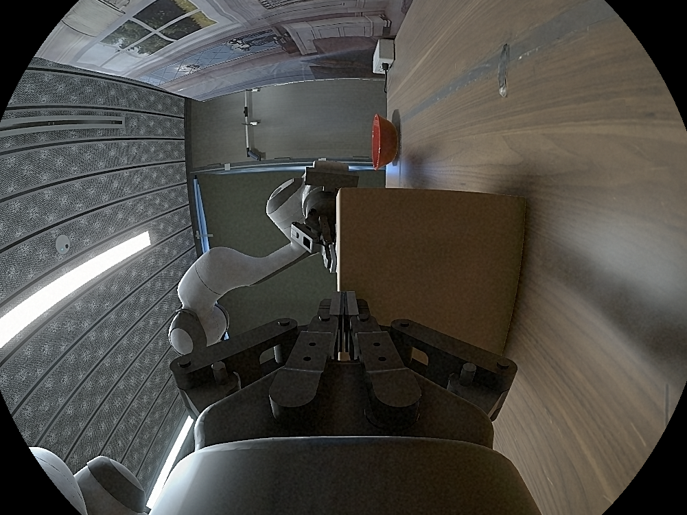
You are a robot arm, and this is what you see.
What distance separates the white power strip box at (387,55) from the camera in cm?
54.3 centimetres
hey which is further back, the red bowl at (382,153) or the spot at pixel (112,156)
The spot at pixel (112,156)
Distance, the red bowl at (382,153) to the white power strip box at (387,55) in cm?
30.6 centimetres
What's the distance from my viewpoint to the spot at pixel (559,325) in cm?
12.5 centimetres
